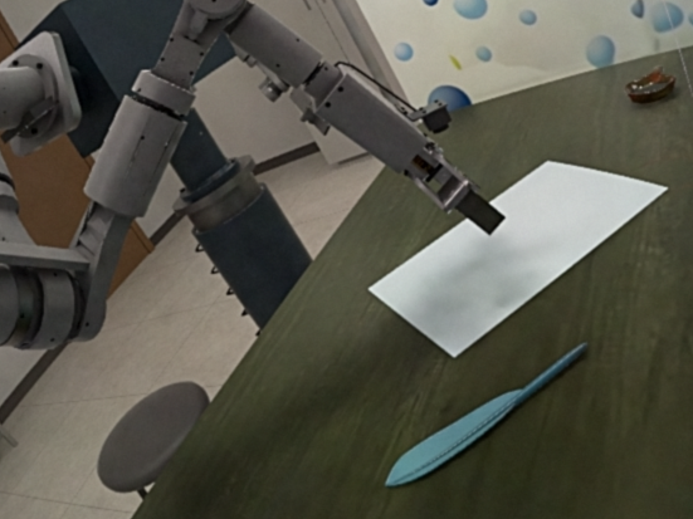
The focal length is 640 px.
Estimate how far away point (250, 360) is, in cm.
75.9
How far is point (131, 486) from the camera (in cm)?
122.1
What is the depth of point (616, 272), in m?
0.575
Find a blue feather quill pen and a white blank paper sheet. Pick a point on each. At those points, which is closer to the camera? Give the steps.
Blue feather quill pen: pixel (425, 453), depth ≈ 50.1 cm
White blank paper sheet: pixel (561, 197), depth ≈ 72.8 cm
Depths: 50.1 < 72.8
Closer: blue feather quill pen
